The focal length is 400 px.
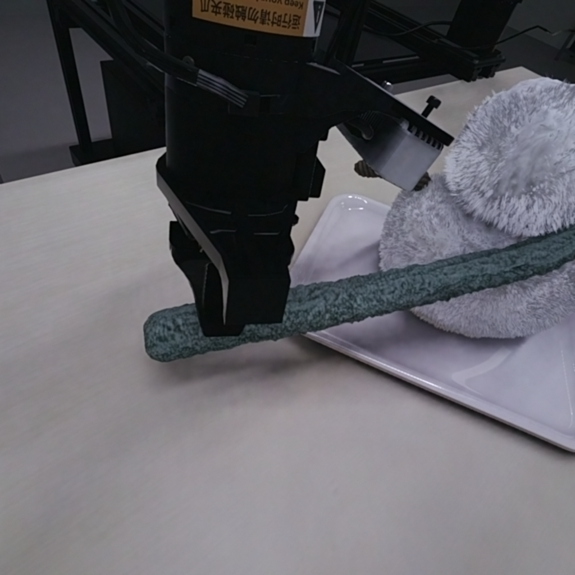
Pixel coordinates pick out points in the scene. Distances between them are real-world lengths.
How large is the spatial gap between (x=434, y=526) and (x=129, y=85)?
108.4cm

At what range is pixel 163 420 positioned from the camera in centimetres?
25.1

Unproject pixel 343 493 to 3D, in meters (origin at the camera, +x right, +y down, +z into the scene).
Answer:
(0.035, 0.126, 0.243)

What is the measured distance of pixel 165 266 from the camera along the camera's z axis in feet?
1.093

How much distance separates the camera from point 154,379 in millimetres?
267

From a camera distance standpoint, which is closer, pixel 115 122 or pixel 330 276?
pixel 330 276

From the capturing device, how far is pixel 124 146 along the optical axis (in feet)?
3.700

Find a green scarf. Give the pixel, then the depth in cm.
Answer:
(501, 268), 23.9 cm

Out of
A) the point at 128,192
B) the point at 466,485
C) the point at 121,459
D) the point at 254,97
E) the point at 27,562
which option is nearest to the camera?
the point at 254,97

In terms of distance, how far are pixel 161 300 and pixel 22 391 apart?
107 mm

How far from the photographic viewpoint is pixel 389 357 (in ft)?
1.015

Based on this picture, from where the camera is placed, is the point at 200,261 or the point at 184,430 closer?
the point at 200,261

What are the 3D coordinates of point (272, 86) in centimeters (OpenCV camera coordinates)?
(-0.5, -7.0, 13.8)

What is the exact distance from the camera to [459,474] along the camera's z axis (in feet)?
0.866

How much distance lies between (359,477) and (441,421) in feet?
0.259

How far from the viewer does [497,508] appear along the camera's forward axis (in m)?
0.254

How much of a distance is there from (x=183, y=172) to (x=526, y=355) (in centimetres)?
31.9

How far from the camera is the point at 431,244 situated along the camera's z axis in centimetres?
28.9
